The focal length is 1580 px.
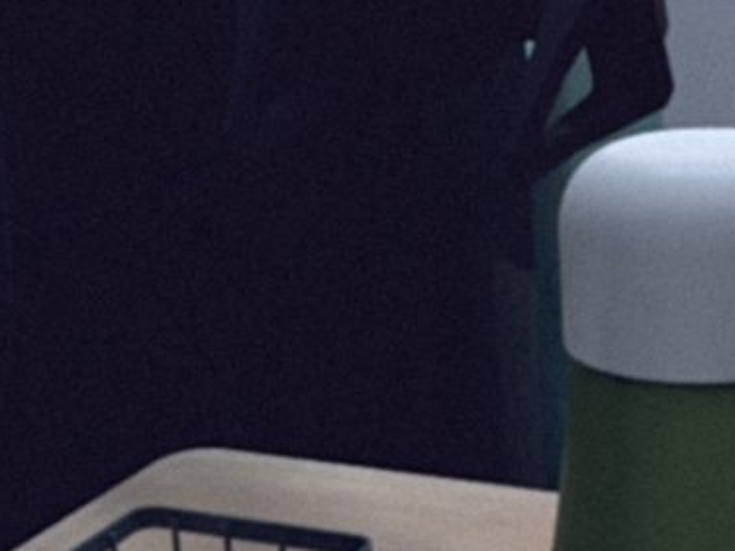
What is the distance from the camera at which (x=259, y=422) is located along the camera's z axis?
1907 mm

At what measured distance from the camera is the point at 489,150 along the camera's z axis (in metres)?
1.887

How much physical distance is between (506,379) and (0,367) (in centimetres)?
60.3

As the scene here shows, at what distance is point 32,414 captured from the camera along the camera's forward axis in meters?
2.159

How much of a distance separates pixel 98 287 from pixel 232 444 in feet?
0.815

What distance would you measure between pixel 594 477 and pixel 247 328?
1.654 metres

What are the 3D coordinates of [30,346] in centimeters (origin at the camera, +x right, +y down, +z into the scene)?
(-43.7, 9.3, 214.4)

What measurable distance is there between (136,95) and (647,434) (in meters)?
1.576

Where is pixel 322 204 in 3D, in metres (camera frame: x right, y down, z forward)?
(-0.049, -0.080, 1.800)

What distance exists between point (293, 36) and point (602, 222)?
0.315m

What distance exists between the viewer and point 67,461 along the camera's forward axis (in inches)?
87.03

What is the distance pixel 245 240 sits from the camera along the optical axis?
1.844 m

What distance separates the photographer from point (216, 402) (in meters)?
1.928

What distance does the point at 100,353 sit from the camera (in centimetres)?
198.6

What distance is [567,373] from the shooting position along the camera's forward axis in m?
2.229

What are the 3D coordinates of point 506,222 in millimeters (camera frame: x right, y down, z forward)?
(171, -65, 1936)

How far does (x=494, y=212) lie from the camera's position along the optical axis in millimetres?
1913

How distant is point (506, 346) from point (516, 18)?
145.8cm
